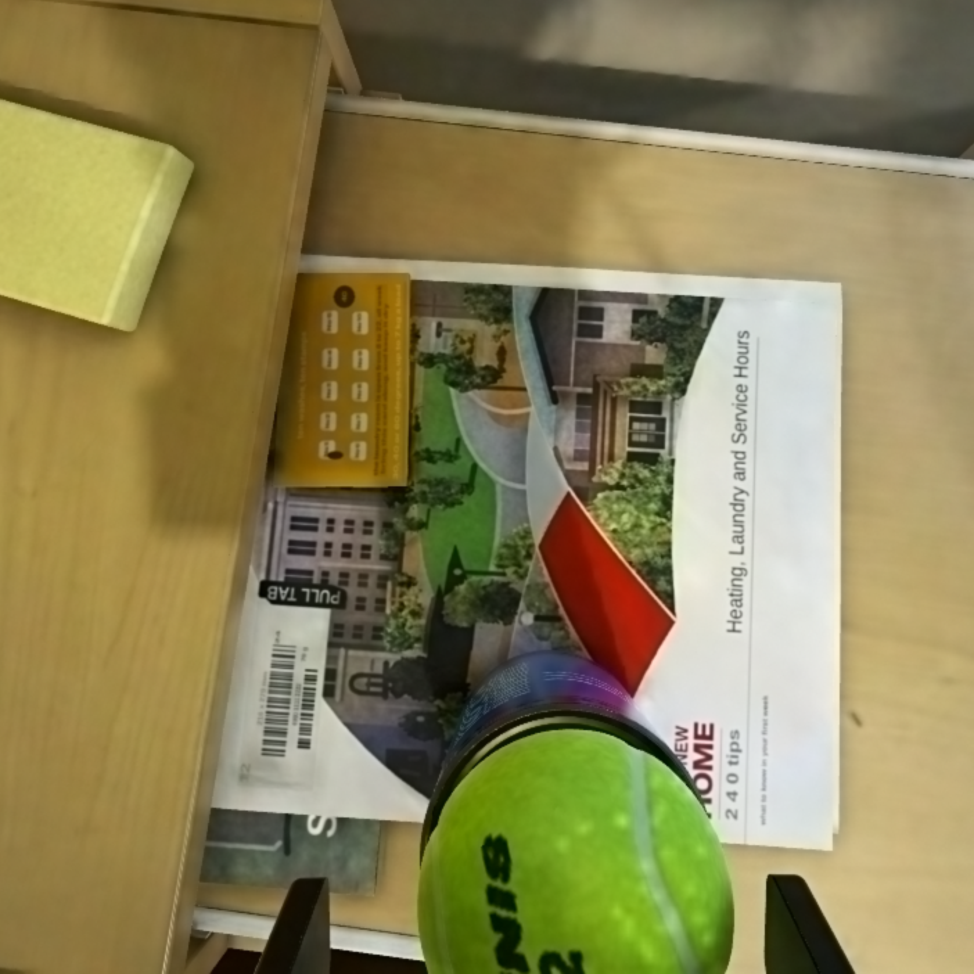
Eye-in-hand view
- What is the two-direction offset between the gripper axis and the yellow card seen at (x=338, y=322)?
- left by 3.2 inches, then up by 5.2 inches
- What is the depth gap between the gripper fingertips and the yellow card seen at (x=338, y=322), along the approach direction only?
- 6.5 inches
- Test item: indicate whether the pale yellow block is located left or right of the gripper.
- left
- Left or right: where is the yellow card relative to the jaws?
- left
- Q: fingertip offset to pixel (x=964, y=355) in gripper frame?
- right by 7.1 inches, then up by 4.7 inches, then forward by 6.7 inches
